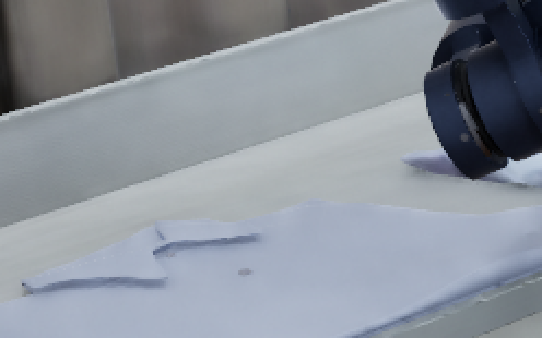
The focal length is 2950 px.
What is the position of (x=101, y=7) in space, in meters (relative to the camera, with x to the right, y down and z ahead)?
(-0.153, -0.146, 2.660)

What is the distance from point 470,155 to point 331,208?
0.656 m

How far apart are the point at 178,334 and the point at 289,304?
0.090 meters

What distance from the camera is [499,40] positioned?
175.9cm

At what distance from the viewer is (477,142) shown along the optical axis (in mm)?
1781

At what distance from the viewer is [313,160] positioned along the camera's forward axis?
8.728 ft

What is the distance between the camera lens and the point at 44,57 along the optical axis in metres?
2.625

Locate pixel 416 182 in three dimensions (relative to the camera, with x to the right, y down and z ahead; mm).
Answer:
(124, 11, 2515)

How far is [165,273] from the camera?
229.3cm

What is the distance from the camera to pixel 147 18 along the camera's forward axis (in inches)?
108.76

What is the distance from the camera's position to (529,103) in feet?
5.768

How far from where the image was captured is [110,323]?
2.188m

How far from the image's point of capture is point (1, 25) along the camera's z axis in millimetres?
2636

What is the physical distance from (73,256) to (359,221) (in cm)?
24.7

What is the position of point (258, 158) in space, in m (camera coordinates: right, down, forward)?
(-0.011, -0.010, 2.704)
